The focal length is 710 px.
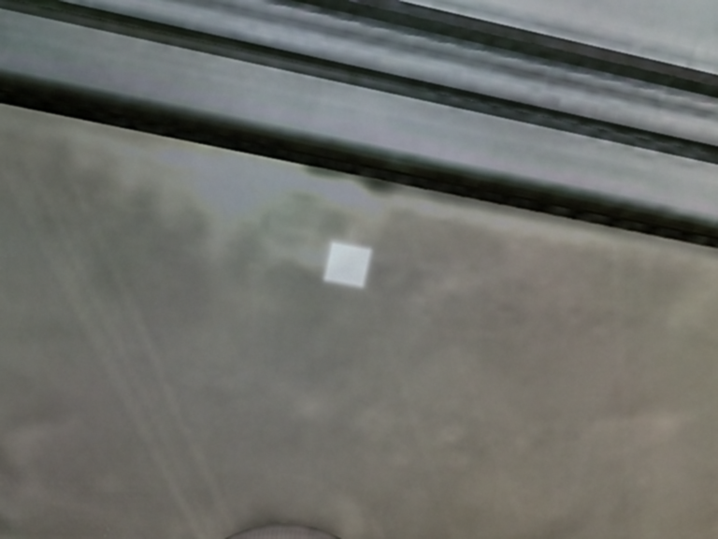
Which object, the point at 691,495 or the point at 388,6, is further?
the point at 691,495

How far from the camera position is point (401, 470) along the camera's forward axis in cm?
10.3

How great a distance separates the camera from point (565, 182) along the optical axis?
9.3 cm

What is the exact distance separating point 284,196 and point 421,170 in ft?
0.06

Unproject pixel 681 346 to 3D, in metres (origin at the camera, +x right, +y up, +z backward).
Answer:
(0.045, -0.011, -0.100)

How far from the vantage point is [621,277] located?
0.10 metres

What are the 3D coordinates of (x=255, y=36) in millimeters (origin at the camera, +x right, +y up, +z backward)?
(-14, 31, -94)

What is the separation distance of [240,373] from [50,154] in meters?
0.04

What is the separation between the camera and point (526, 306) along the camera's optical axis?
0.10 metres

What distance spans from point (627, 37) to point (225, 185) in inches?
2.07

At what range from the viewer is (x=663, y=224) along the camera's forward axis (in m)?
0.10

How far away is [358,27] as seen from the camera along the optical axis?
9.4 centimetres

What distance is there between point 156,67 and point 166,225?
19 mm

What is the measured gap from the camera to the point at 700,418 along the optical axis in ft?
0.34

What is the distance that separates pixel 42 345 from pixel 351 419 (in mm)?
43

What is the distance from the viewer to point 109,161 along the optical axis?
3.44 inches

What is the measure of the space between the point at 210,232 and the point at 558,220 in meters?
0.04

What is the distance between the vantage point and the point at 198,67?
0.09m

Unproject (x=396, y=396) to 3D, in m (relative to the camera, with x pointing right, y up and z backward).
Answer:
(0.005, -0.018, -0.099)
